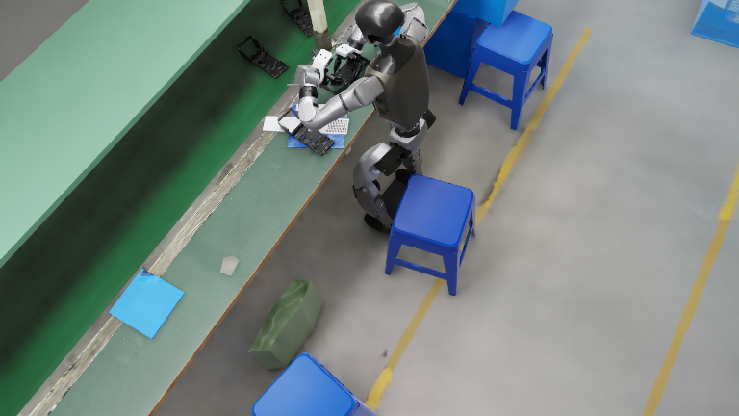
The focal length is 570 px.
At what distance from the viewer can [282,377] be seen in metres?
1.979

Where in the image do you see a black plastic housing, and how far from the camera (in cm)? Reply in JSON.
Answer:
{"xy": [308, 30], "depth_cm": 230.3}

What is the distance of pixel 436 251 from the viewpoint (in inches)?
87.92

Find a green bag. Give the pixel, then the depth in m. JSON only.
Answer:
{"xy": [299, 313], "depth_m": 2.244}

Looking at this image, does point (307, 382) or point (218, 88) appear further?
point (218, 88)

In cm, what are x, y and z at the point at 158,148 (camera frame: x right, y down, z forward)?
(-78.2, -21.9, 209.4)

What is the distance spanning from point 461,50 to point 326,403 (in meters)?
1.862

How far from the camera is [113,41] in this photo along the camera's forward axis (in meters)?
1.691

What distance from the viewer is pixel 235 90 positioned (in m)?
2.194

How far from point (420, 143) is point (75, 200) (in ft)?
4.118

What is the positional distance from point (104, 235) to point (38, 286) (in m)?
0.258

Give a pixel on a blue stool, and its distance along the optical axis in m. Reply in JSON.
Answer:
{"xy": [495, 48], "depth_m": 2.576}

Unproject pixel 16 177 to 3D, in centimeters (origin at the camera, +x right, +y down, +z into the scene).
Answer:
(-93.0, -8.0, 149.3)

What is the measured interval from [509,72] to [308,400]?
1688 mm

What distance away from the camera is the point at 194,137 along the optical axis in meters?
2.106

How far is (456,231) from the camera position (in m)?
2.181

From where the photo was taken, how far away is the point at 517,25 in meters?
2.628

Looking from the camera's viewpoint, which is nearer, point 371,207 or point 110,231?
point 110,231

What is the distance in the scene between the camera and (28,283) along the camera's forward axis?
188.4 cm

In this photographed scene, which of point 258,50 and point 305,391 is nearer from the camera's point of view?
point 305,391
